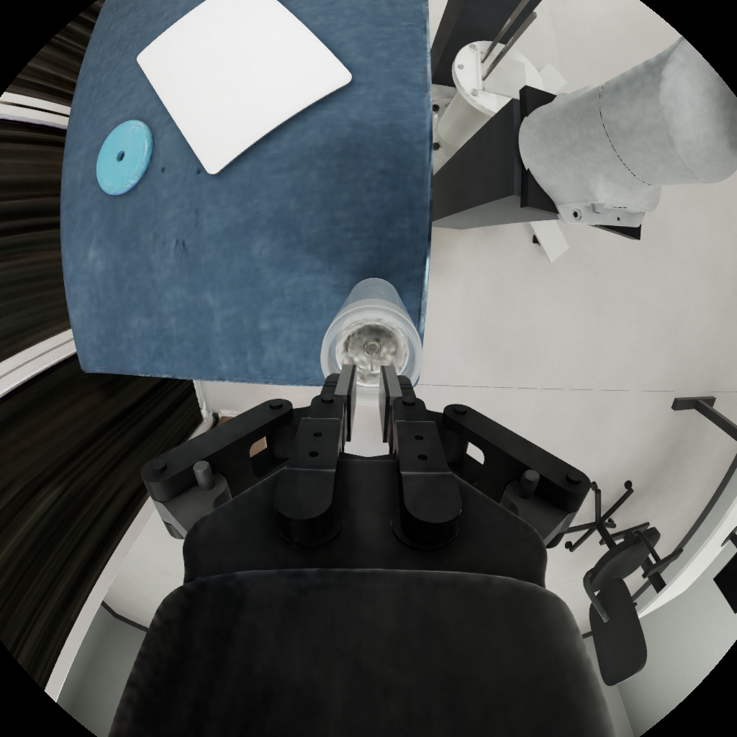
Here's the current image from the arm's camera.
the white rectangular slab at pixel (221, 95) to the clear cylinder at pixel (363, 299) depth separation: 1.6 inches
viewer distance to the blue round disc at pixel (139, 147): 10.7 inches
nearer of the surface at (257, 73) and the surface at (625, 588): the surface at (257, 73)
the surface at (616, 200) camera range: 8.8 inches
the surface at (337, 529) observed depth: 2.4 inches
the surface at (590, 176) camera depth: 8.5 inches
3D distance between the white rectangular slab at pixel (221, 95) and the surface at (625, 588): 79.2 inches
